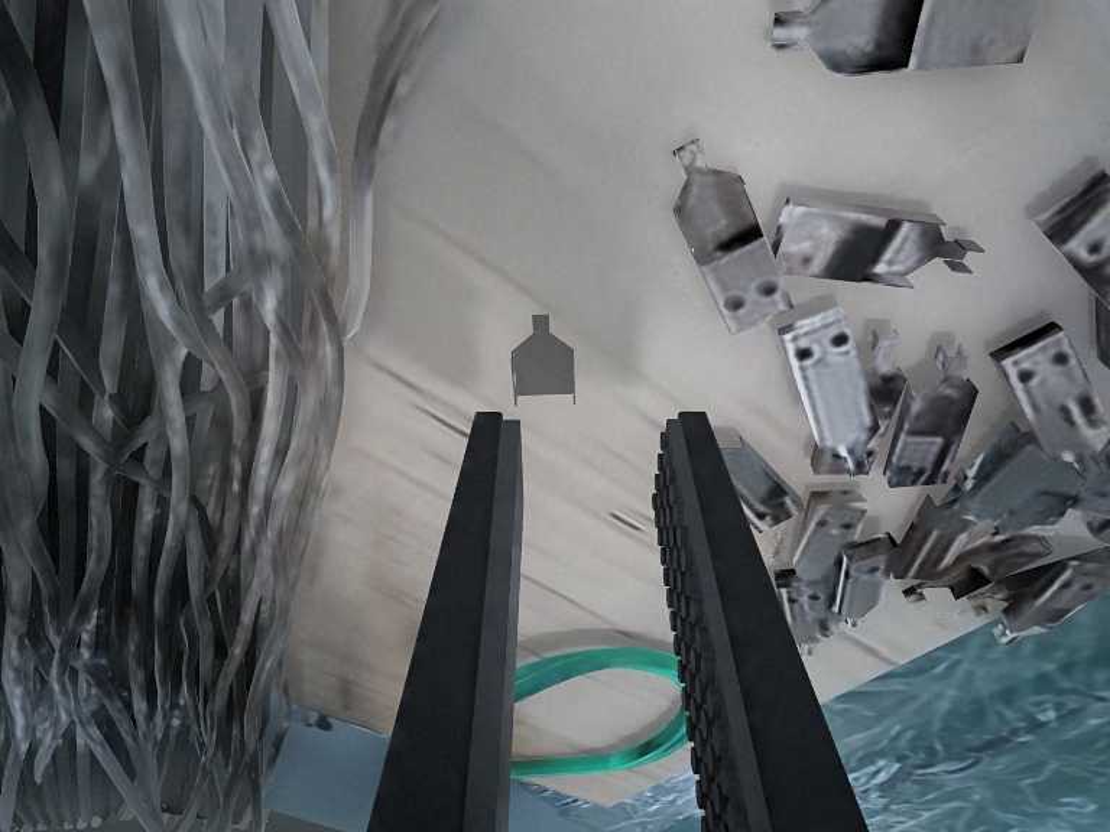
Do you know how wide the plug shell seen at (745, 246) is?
approximately 0.5 inches

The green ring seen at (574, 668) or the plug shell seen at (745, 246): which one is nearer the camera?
the plug shell

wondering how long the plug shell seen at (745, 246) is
approximately 1.4 inches

